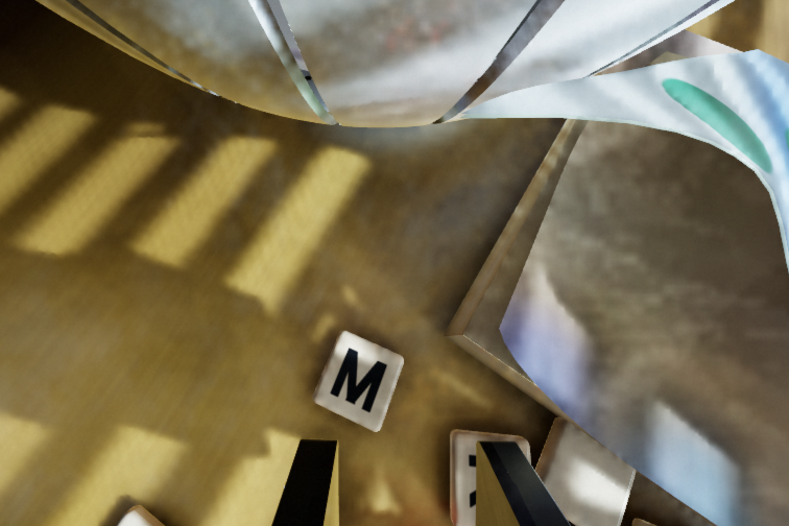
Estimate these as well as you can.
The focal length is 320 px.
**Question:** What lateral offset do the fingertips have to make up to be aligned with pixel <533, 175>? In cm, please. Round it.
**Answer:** Best guess: 5 cm right.

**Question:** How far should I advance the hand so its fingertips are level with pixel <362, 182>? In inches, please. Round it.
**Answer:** That'd be 2 in.

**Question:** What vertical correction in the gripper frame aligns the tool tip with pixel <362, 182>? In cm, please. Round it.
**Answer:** For the arm to point straight at pixel <362, 182>, its up/down shift in the tool frame is 6 cm up.

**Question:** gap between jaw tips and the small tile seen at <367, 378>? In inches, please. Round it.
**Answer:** The small tile seen at <367, 378> is 1 in away.

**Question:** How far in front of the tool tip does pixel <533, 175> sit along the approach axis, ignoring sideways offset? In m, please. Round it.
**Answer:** Estimated 0.05 m.

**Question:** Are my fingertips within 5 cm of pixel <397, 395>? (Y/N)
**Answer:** Y

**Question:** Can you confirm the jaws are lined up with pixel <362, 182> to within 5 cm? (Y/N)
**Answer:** N

